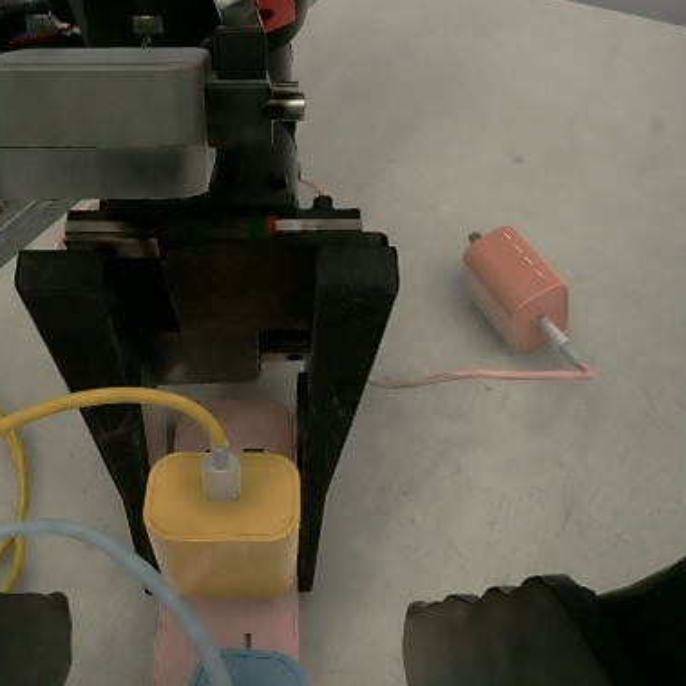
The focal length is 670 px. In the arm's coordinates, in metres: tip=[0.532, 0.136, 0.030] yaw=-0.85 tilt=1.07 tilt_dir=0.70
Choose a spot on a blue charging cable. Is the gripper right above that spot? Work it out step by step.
Blue charging cable: at (6, 533)
Spot straight below the gripper: (247, 682)
Error right in the image ≈ -0.054 m
Error up in the image ≈ 0.025 m
Image right, in the arm's axes = (cos(yaw), sin(yaw)) = (cos(-0.85), sin(-0.85)) = (0.660, -0.751)
Image up, in the arm's axes = (-sin(yaw), cos(yaw)) = (0.751, 0.660)
Move = error right × image right + error up × image up = -0.054 × (0.660, -0.751) + 0.025 × (0.751, 0.660) = (-0.017, 0.057) m
Target = tip + move = (0.532, 0.136) + (-0.017, 0.057) = (0.515, 0.193) m
Distance to move = √((-0.017)² + 0.057²) = 0.059 m
Lined up (within 0.02 m)? 0.059 ≥ 0.02, so no
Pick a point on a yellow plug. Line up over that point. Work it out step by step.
Yellow plug: at (187, 556)
Spot straight below the gripper: (247, 682)
Error right in the image ≈ -0.019 m
Error up in the image ≈ 0.036 m
Image right, in the arm's axes = (cos(yaw), sin(yaw)) = (cos(-0.85), sin(-0.85)) = (0.660, -0.751)
Image up, in the arm's axes = (-sin(yaw), cos(yaw)) = (0.751, 0.660)
Move = error right × image right + error up × image up = -0.019 × (0.660, -0.751) + 0.036 × (0.751, 0.660) = (0.014, 0.038) m
Target = tip + move = (0.532, 0.136) + (0.014, 0.038) = (0.546, 0.174) m
Distance to move = √(0.014² + 0.038²) = 0.040 m
Lined up already (within 0.02 m)? 0.040 ≥ 0.02, so no
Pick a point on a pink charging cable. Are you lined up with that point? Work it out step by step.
Pink charging cable: at (583, 375)
Spot straight below the gripper: (247, 682)
Error right in the image ≈ 0.121 m
Error up in the image ≈ 0.117 m
Image right, in the arm's axes = (cos(yaw), sin(yaw)) = (cos(-0.85), sin(-0.85)) = (0.660, -0.751)
Image up, in the arm's axes = (-sin(yaw), cos(yaw)) = (0.751, 0.660)
Move = error right × image right + error up × image up = 0.121 × (0.660, -0.751) + 0.117 × (0.751, 0.660) = (0.168, -0.014) m
Target = tip + move = (0.532, 0.136) + (0.168, -0.014) = (0.700, 0.122) m
Distance to move = √(0.168² + (-0.014)²) = 0.169 m
Lined up (within 0.02 m)? 0.169 ≥ 0.02, so no
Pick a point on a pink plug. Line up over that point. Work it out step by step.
Pink plug: at (513, 265)
Spot straight below the gripper: (247, 682)
Error right in the image ≈ 0.107 m
Error up in the image ≈ 0.180 m
Image right, in the arm's axes = (cos(yaw), sin(yaw)) = (cos(-0.85), sin(-0.85)) = (0.660, -0.751)
Image up, in the arm's axes = (-sin(yaw), cos(yaw)) = (0.751, 0.660)
Move = error right × image right + error up × image up = 0.107 × (0.660, -0.751) + 0.180 × (0.751, 0.660) = (0.206, 0.038) m
Target = tip + move = (0.532, 0.136) + (0.206, 0.038) = (0.738, 0.174) m
Distance to move = √(0.206² + 0.038²) = 0.209 m
Lined up already (within 0.02 m)? 0.209 ≥ 0.02, so no
